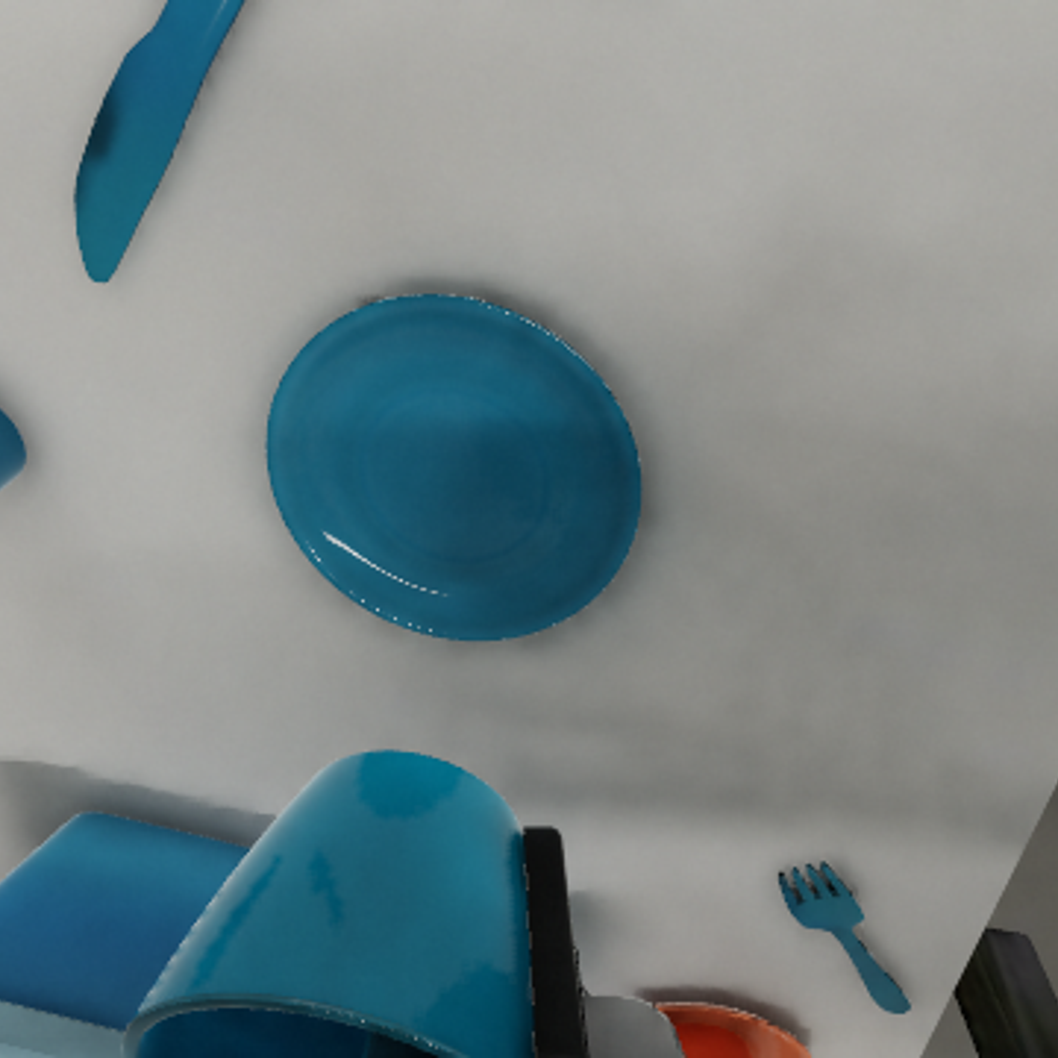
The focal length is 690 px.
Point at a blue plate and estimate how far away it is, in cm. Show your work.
Location: (474, 454)
Edges: (267, 467), (640, 467)
Span in the image = 640 − 267 = 373 px
Physical span ≈ 9.8 cm
Depth = focal length × physical span / span in the image = 690 × 9.8 / 373 = 18.1 cm
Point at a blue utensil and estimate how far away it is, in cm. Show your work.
Location: (133, 139)
Edges: (100, 108), (176, 144)
Span in the image = √((176 − 100)² + (144 − 108)²) = 84 px
Physical span ≈ 1.8 cm
Depth = focal length × physical span / span in the image = 690 × 1.8 / 84 = 14.8 cm
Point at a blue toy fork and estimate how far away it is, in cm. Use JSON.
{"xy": [830, 906], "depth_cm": 25.2}
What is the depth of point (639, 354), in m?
0.164
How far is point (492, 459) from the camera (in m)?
0.179
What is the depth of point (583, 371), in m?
0.157
